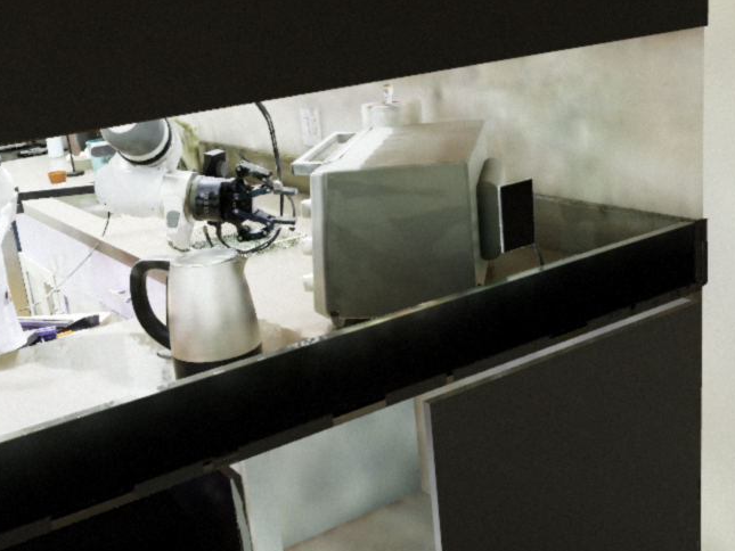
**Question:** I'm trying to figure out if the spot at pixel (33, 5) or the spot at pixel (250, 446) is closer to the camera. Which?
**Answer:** The spot at pixel (33, 5) is nearer.

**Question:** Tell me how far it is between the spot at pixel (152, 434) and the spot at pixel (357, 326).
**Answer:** About 0.32 meters.

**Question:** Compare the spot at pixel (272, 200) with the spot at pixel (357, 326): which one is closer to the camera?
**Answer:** The spot at pixel (357, 326), it seems.

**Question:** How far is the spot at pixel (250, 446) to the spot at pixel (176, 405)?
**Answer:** ~0.13 meters

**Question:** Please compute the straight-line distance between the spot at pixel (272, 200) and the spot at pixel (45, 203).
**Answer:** Best guess: 0.85 meters.

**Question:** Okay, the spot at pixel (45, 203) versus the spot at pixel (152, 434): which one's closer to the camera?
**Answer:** The closer one is the spot at pixel (152, 434).

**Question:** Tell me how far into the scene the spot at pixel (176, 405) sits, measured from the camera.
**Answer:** About 1.16 meters.

